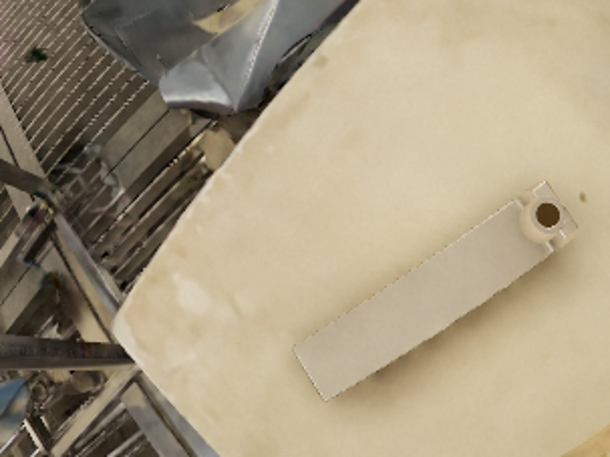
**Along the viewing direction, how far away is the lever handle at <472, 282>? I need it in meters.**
0.178 m.

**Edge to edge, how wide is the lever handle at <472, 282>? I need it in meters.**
0.026 m.

